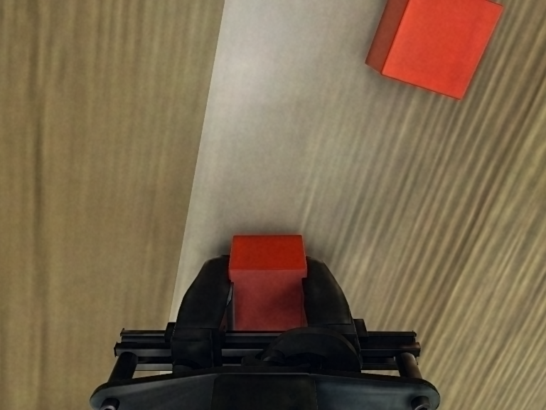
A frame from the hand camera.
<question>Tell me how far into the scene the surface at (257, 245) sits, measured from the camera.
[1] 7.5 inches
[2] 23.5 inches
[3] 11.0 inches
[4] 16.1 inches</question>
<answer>1</answer>
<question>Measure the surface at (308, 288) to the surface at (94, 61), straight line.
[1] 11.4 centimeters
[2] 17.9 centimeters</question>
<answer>1</answer>
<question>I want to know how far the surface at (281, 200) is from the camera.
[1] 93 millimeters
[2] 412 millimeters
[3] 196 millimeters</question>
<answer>3</answer>
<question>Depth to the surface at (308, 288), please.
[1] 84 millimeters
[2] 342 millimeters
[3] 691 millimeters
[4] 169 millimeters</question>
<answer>4</answer>
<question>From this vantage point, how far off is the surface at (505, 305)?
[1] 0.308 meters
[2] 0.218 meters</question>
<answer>2</answer>
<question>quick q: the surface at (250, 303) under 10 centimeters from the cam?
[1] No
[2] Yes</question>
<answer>1</answer>
